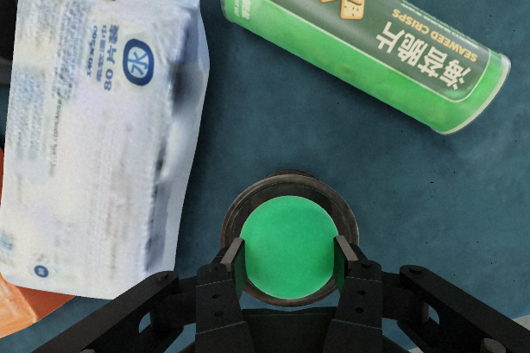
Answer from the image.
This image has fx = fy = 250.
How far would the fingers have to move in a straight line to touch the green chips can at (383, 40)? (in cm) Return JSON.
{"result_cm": 15.0}
